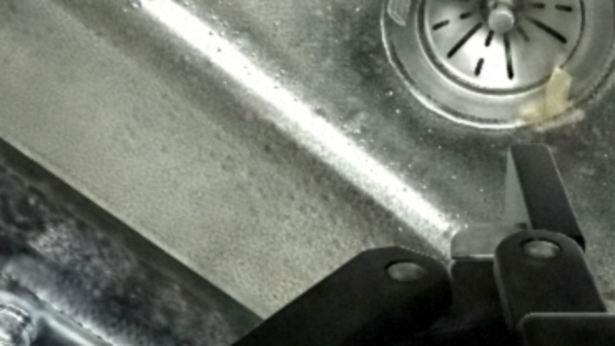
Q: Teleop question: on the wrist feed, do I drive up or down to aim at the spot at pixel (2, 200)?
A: down
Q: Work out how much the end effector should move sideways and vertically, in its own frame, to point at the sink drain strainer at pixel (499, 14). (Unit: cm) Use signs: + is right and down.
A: 1.3, 4.7
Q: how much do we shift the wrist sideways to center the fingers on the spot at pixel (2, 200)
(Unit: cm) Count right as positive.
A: -20.0
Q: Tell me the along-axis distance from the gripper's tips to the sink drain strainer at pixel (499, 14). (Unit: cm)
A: 31.2
